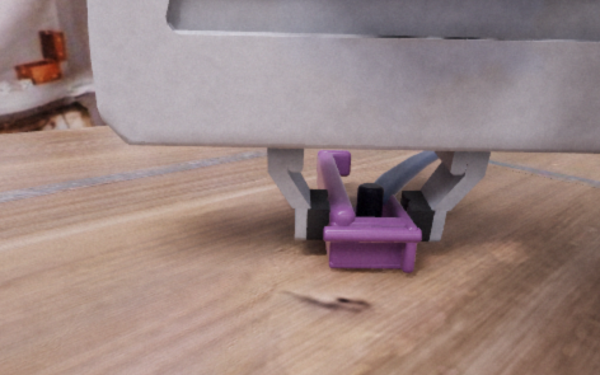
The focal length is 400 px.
Query: Out of the spot at pixel column 167, row 15 and the spot at pixel column 144, row 289, which is closer in?
Result: spot at pixel column 167, row 15
Query: Of the spot at pixel column 562, row 345 and the spot at pixel column 449, row 209, which lies nearer to the camera?
Result: spot at pixel column 562, row 345
Query: Could you tell me how far apart the spot at pixel column 167, row 15 and the spot at pixel column 422, row 148 really are, in millimeters? Digits only.
Result: 95
Query: What's the z-distance of the spot at pixel column 531, row 355 from the camera, in millimeters? Digits only.
Result: 120
Query: Find the distance between the spot at pixel column 70, row 219 and the camera. Answer in millimeters. Digits only.
Result: 212
Query: Tell me how far it is between the spot at pixel column 562, row 345 and the spot at pixel column 70, row 219. Answer in millimeters. Digits only.
Result: 224
Query: Check whether the distance from the camera to the spot at pixel column 422, row 148 is below 73 mm. Yes or no?
Result: No
